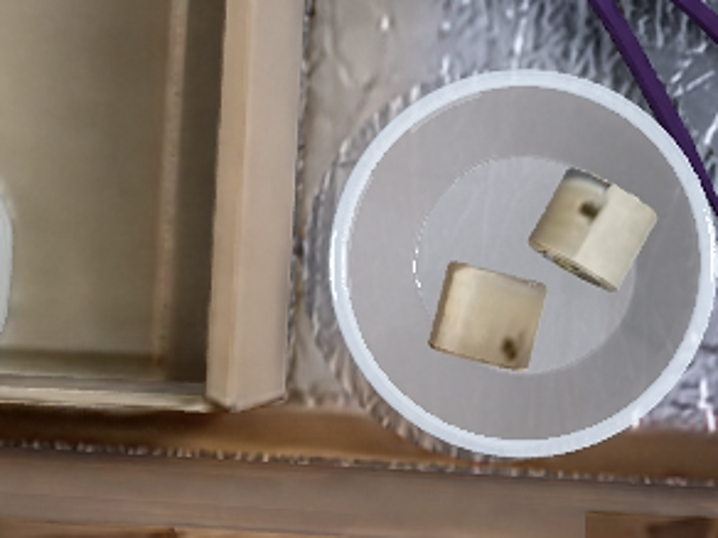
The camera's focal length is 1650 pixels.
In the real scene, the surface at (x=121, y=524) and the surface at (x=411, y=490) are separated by 7.1 cm, point to point.
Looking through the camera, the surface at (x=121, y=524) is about 22.0 cm away.
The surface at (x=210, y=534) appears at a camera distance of 21.5 cm.
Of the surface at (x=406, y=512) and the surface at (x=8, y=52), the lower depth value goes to the surface at (x=406, y=512).
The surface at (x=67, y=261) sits 32.5 cm from the camera.
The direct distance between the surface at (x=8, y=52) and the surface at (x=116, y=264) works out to 4.7 cm.
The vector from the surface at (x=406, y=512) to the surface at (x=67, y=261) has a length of 10.7 cm.
